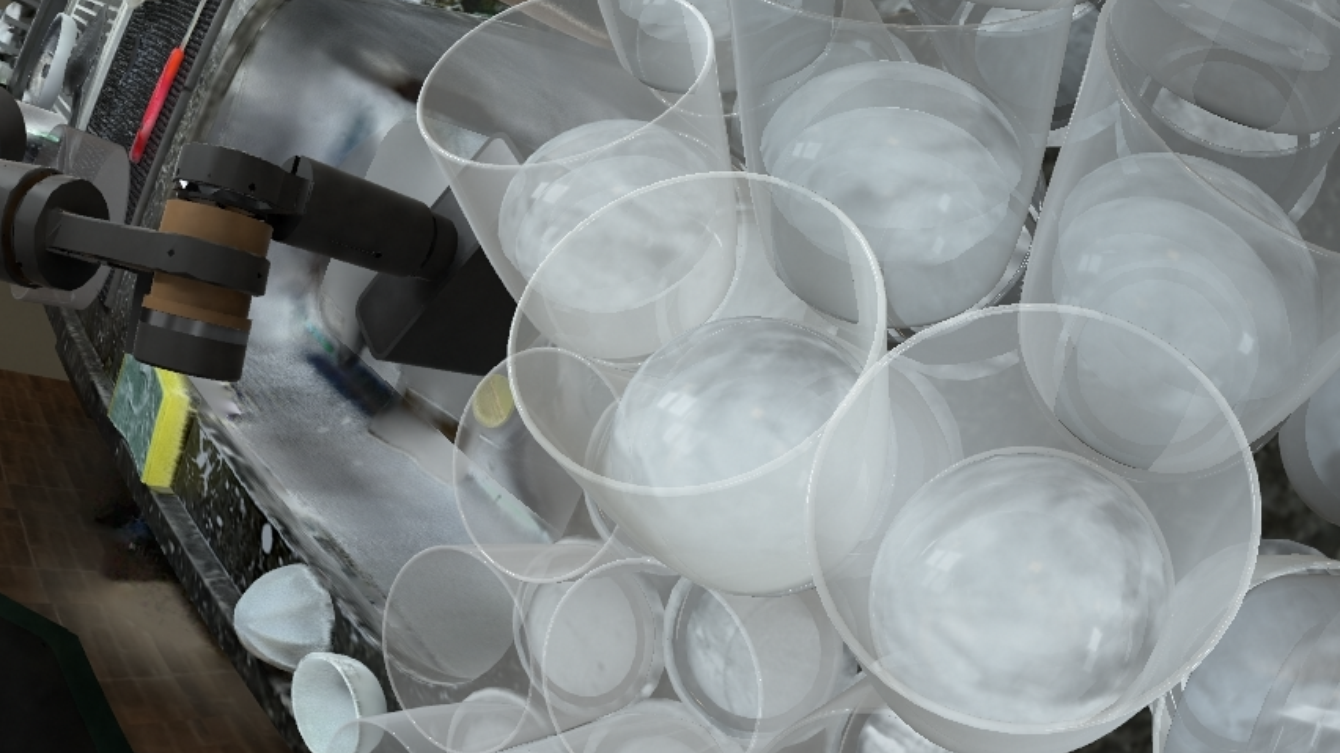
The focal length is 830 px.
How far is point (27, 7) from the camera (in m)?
1.246
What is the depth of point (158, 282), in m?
0.295
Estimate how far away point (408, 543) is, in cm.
54.6
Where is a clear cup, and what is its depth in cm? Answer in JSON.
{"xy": [969, 646], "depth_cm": 14.9}
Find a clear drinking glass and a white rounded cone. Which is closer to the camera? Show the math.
Clear drinking glass: pixel (724, 433), depth ≈ 19.0 cm
White rounded cone: pixel (302, 623), depth ≈ 41.3 cm
Depths: 19.0 < 41.3
Closer to the camera: clear drinking glass
